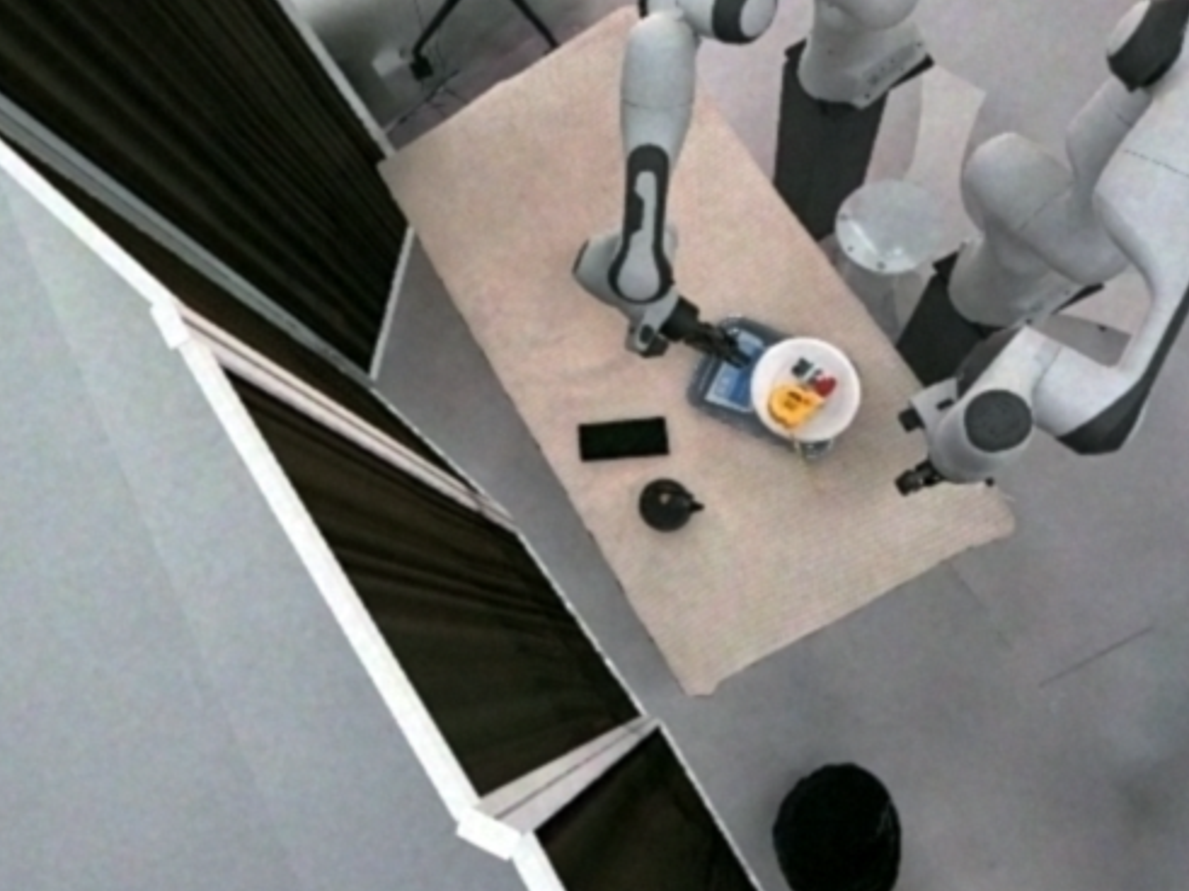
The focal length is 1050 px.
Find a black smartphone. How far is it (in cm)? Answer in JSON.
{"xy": [599, 439], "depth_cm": 191.4}
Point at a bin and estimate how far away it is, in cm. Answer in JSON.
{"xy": [836, 834], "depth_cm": 229.6}
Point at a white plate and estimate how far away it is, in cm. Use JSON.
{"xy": [778, 374], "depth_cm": 181.4}
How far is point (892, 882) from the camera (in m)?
2.032
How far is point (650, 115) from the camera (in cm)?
153.1
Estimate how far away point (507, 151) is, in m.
2.114
